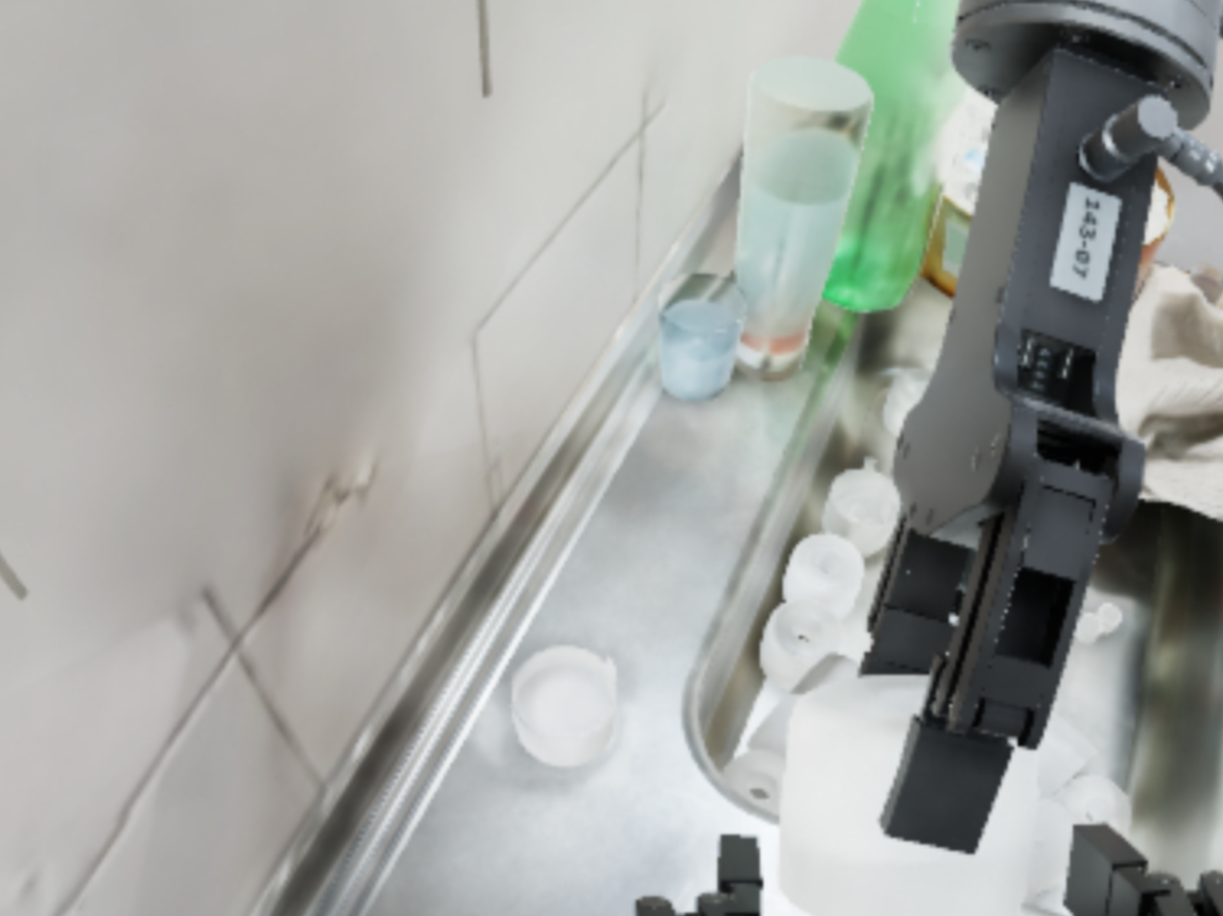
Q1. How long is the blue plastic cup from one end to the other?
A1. around 8.4 centimeters

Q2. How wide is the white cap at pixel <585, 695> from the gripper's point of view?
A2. around 5.3 centimeters

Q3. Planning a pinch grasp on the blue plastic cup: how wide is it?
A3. around 5.2 centimeters

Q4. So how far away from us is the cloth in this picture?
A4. around 64.8 centimeters

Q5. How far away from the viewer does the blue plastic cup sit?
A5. around 67.7 centimeters

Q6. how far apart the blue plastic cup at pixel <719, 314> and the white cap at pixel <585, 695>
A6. around 28.8 centimeters

